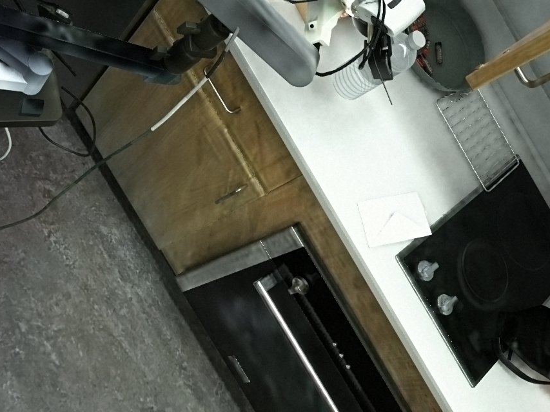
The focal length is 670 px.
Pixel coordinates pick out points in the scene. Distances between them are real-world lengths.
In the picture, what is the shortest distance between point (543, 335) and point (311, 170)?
23.11 inches

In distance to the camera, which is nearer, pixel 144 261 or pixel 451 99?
pixel 451 99

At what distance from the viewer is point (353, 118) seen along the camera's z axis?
1.337 m

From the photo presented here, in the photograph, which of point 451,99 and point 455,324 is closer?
point 455,324

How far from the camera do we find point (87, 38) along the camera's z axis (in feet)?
2.114

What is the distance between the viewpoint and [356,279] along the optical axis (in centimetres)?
132.7

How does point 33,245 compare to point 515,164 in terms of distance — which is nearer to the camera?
point 515,164

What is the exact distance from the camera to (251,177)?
4.646 feet

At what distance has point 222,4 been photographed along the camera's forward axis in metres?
0.580

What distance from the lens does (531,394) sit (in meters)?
1.399

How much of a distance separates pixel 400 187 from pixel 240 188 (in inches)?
13.03

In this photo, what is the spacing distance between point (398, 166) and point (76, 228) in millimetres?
961

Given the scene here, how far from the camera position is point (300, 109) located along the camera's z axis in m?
1.271

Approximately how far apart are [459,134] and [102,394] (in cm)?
113.3

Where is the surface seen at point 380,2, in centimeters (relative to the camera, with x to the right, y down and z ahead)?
(14.8, -28.5, 94.2)

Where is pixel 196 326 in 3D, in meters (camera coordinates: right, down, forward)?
(-0.231, 0.358, 1.987)

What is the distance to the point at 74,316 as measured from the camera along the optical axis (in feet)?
5.925
